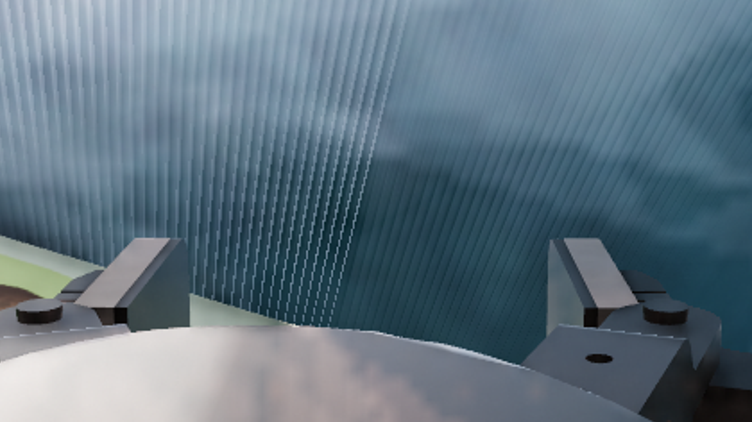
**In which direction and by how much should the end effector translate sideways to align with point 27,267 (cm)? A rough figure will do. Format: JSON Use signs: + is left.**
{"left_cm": 6}

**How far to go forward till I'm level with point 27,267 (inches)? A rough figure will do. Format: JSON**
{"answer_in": 2}

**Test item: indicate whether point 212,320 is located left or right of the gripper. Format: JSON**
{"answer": "left"}

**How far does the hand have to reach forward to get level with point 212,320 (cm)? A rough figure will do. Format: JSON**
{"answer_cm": 4}

